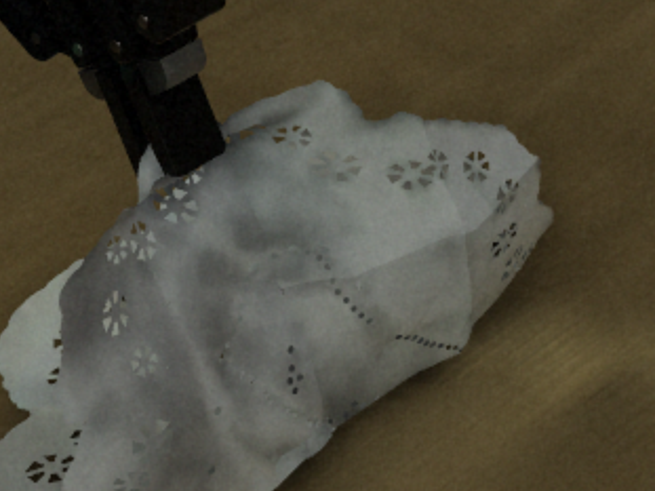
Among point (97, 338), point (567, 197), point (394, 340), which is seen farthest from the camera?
point (567, 197)

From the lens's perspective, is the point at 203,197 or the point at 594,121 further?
the point at 594,121

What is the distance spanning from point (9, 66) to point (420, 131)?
19.4 centimetres

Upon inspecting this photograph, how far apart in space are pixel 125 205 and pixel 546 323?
0.485ft

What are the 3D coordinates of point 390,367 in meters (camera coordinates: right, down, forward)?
(0.020, 0.039, 1.114)

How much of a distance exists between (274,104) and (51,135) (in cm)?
15.3

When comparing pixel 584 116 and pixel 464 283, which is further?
pixel 584 116

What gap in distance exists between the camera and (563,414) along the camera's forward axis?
112.5cm

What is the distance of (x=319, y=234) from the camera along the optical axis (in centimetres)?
108.7

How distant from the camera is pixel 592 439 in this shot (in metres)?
1.119

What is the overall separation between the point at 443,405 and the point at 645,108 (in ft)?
0.486

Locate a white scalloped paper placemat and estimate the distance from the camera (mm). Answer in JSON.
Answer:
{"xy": [352, 272], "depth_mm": 1086}

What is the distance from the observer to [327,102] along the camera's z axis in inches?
42.14

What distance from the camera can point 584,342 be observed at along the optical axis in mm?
1144

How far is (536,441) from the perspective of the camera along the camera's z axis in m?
1.118

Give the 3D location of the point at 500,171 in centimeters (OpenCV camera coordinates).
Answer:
(5.4, -2.3, 110.5)

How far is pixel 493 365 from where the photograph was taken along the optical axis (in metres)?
1.137

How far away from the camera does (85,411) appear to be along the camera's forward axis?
40.38 inches
